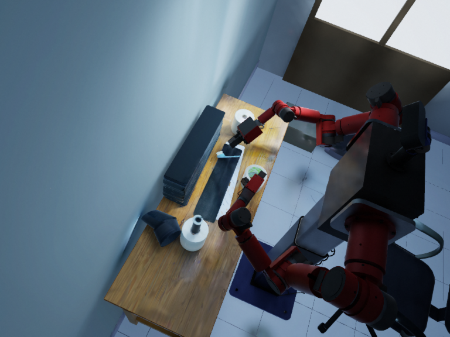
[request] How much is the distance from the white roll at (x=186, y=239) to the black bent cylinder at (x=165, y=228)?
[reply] 0.09m
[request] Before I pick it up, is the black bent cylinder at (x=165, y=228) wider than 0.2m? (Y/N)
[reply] N
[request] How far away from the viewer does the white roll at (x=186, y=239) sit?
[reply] 1.24m
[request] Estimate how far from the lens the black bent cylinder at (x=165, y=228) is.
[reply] 1.24m
